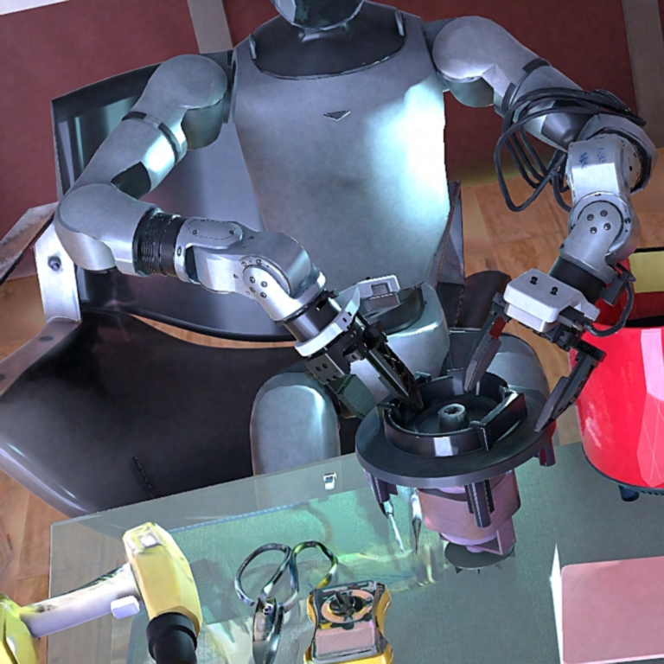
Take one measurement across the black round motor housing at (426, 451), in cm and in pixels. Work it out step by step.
Real span ≈ 15.6 cm
Edge pixels: (360, 422), (518, 491)
Span in the image = √((518 - 360)² + (491 - 422)²) = 172 px
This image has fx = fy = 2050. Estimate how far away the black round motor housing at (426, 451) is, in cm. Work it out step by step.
Depth = focal length × real span / span in the image = 2050 × 15.6 / 172 = 185.9 cm
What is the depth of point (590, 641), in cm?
174.8
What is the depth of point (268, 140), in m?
2.001
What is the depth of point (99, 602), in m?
1.917
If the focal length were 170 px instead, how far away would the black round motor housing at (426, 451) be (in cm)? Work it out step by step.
Depth = focal length × real span / span in the image = 170 × 15.6 / 172 = 15.4 cm
